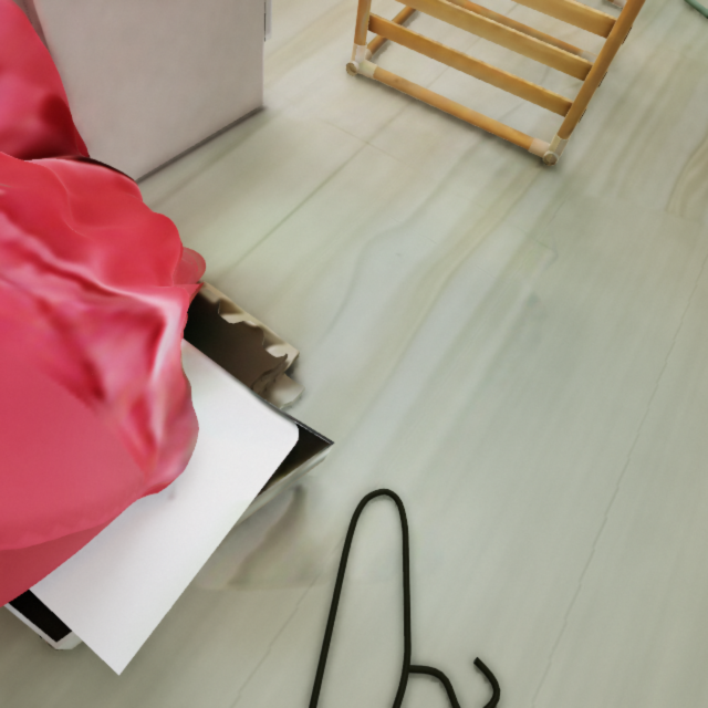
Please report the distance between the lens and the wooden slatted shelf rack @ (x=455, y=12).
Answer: 71.4 cm.
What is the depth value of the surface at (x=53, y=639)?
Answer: 35.9 cm.
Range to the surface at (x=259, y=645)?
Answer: 43.6 cm.
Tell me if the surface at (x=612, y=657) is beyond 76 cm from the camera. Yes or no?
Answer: No.
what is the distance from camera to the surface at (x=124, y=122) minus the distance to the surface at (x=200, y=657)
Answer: 17.1 cm.
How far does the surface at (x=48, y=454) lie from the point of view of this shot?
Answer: 32.3 cm.
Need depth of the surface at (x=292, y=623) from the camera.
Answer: 44.8 cm.
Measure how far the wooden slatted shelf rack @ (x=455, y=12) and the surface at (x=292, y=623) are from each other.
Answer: 72.1 cm.
